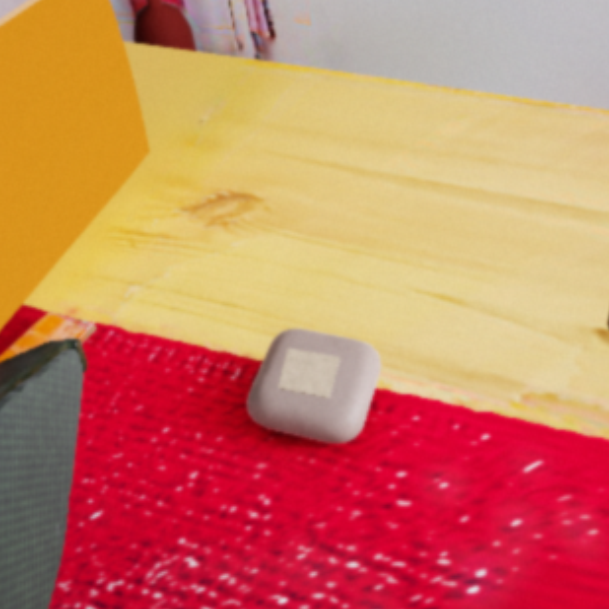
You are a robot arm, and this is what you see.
Query: I need the width of the grey compact case at (x=338, y=401). In millimetres, please. Reply in plain English.
Result: The width across the grey compact case at (x=338, y=401) works out to 52 millimetres.
Query: What's the camera depth reading for the grey compact case at (x=338, y=401) (millimetres)? Reply in plain English.
Result: Relative to the camera, the grey compact case at (x=338, y=401) sits at a depth of 293 millimetres.
